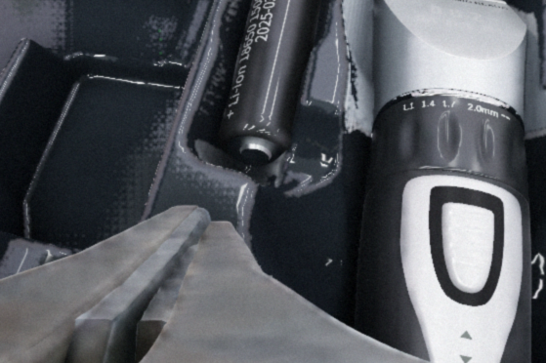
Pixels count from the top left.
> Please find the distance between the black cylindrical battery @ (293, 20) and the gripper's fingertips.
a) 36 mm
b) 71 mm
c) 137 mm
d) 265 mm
b
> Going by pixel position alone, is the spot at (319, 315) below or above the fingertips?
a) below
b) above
a
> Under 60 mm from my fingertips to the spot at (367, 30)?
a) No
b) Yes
a
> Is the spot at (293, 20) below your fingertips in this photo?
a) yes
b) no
b
